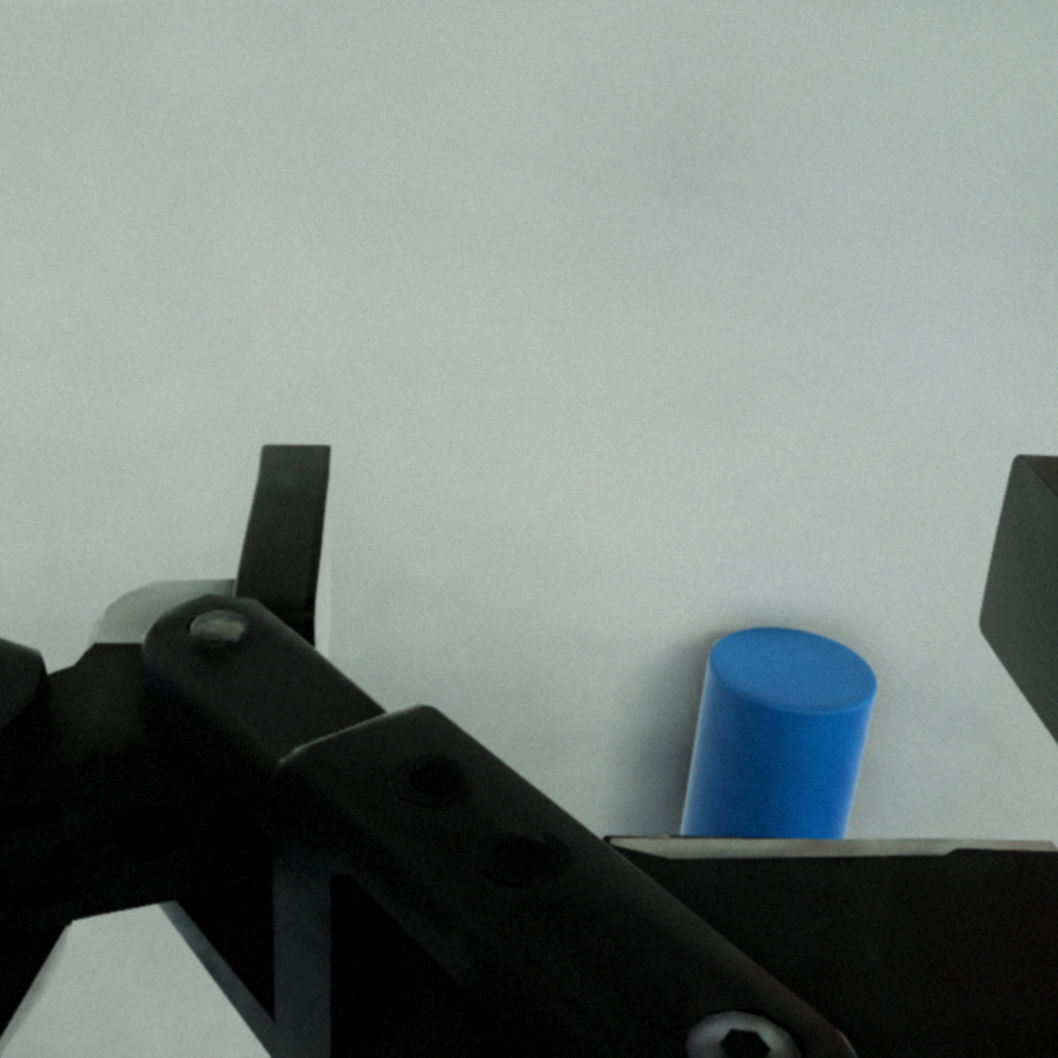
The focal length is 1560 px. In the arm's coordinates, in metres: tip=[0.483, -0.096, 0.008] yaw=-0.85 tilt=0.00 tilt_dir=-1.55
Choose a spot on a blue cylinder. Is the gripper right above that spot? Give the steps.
Blue cylinder: pixel (810, 712)
Spot straight below the gripper: (550, 263)
Offset right in the image ≈ 0.046 m
Offset up in the image ≈ -0.069 m
Image right, in the arm's axes = (cos(yaw), sin(yaw)) = (cos(-0.85), sin(-0.85)) = (0.660, -0.751)
Image up, in the arm's axes = (-sin(yaw), cos(yaw)) = (0.751, 0.660)
Move = offset right × image right + offset up × image up = 0.046 × (0.660, -0.751) + (-0.069) × (0.751, 0.660) = (-0.021, -0.080) m
New position = tip + move = (0.483, -0.096) + (-0.021, -0.080) = (0.462, -0.176) m
Length of the move = √((-0.021)² + (-0.080)²) = 0.083 m
Lined up (within 0.02 m)? 0.083 ≥ 0.02, so no
